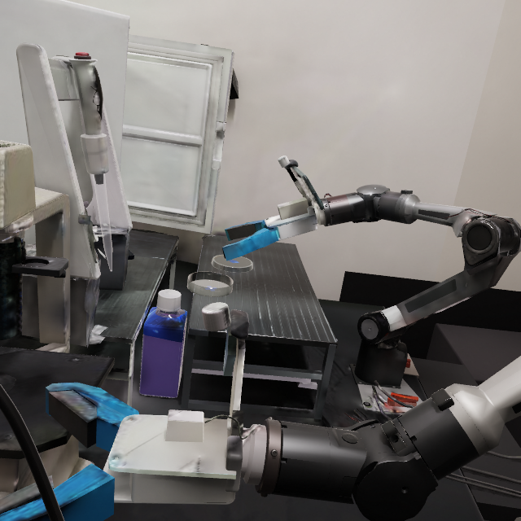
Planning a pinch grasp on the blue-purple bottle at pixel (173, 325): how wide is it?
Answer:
around 6.9 centimetres
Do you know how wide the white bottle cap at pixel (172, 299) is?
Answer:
around 3.9 centimetres
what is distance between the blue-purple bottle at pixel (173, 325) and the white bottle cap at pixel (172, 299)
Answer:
around 4.4 centimetres
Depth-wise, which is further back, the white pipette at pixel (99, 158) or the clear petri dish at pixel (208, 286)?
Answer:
the clear petri dish
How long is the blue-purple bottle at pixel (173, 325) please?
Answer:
around 15.5 centimetres
